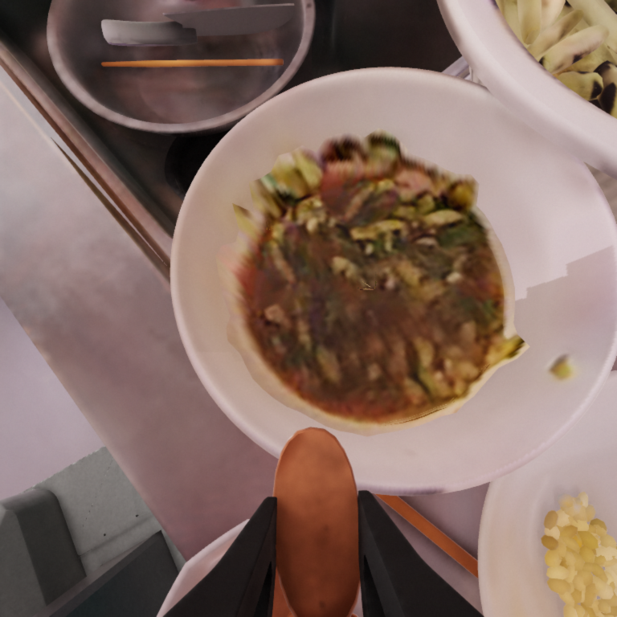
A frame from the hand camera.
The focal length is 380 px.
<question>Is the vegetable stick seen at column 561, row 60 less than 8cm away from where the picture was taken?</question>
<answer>No</answer>
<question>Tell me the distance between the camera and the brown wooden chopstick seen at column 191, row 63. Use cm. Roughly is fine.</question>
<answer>50cm</answer>
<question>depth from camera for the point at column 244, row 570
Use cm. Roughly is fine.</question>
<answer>7cm</answer>
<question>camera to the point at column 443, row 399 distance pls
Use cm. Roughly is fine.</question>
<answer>18cm</answer>
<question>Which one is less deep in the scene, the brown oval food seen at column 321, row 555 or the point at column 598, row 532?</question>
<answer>The brown oval food seen at column 321, row 555</answer>
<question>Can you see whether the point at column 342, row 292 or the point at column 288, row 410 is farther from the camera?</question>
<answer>The point at column 342, row 292</answer>
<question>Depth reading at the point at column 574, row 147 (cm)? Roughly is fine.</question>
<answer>15cm</answer>
